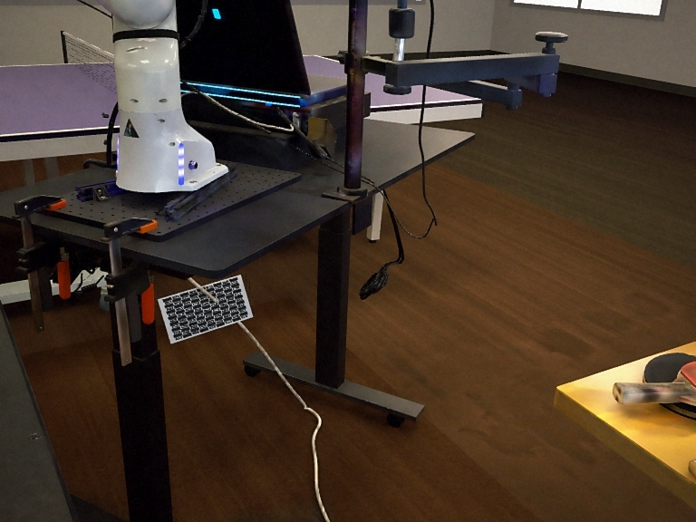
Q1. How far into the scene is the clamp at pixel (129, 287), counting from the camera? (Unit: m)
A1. 1.17

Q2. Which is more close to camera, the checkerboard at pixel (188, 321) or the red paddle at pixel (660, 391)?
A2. red paddle

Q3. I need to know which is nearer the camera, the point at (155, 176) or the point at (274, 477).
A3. point at (155, 176)

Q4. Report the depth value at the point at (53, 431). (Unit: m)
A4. 2.02

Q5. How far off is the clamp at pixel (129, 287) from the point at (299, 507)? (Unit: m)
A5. 0.87

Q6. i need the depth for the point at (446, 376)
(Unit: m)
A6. 2.36

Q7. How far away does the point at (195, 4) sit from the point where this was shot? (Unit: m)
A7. 1.50

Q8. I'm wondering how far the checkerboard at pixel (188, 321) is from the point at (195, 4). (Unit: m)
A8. 0.77

